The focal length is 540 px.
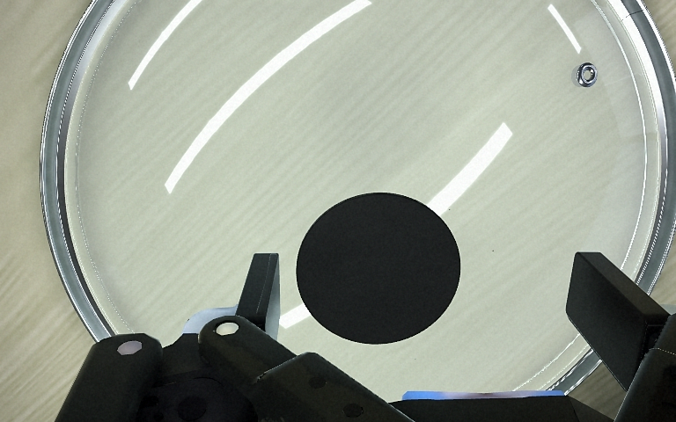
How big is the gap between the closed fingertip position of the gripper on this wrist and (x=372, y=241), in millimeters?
19

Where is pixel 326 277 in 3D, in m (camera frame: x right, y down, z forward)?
(-0.004, 0.023, 0.187)

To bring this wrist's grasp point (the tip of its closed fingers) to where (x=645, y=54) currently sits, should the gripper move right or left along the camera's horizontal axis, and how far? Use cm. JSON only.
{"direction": "right", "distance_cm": 10.0}

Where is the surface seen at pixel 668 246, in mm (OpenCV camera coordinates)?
(149, 16, 244)

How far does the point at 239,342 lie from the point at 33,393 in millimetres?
229

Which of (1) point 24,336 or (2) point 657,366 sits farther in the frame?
(1) point 24,336

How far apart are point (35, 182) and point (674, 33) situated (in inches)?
11.17

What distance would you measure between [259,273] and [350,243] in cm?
4.9

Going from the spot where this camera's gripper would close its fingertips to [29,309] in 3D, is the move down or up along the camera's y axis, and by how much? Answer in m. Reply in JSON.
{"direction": "down", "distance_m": 0.031}

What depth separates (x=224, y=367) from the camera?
103mm

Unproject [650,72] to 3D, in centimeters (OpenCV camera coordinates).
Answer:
(12.9, -5.7, 22.3)

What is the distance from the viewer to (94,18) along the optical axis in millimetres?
207

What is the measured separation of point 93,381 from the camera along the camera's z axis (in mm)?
96

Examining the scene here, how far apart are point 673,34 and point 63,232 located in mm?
276

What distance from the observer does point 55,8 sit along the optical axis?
0.217 meters

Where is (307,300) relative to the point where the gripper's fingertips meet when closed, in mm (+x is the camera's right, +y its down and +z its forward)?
(-36, 15, 19)

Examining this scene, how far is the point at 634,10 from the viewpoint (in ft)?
0.696

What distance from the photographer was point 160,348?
107 millimetres

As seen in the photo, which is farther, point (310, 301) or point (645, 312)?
point (310, 301)

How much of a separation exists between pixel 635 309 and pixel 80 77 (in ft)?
0.686

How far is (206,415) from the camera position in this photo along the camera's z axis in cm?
11.0

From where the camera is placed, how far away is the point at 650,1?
22.3 cm

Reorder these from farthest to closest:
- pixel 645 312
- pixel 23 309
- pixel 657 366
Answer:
pixel 23 309 → pixel 645 312 → pixel 657 366

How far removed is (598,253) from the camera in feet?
0.503

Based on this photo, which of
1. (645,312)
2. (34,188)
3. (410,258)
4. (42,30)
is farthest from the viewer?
(34,188)

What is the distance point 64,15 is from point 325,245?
0.144 metres

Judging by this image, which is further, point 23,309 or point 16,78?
point 23,309
